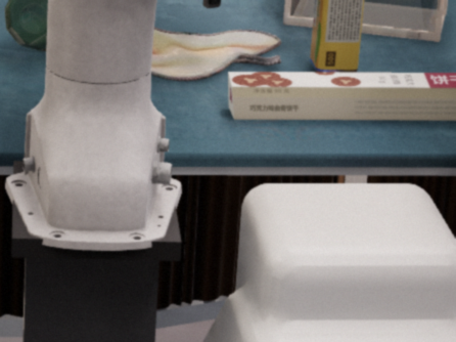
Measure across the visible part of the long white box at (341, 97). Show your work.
Physical span ~ 5.8 cm
Edges: (341, 119), (342, 72)
Span in pixels = sqrt((342 - 341)**2 + (119 - 72)**2) = 47 px
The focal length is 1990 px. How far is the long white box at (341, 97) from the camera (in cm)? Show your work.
Distance from the camera = focal length * physical span / span in pixels = 1990 * 5.8 / 47 = 245.6 cm
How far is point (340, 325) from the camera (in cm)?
198.2
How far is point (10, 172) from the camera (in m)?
2.263
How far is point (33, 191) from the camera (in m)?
2.091
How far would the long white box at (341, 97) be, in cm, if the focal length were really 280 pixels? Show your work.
Distance from the camera = focal length * physical span / span in pixels = 280 * 5.8 / 47 = 34.6 cm
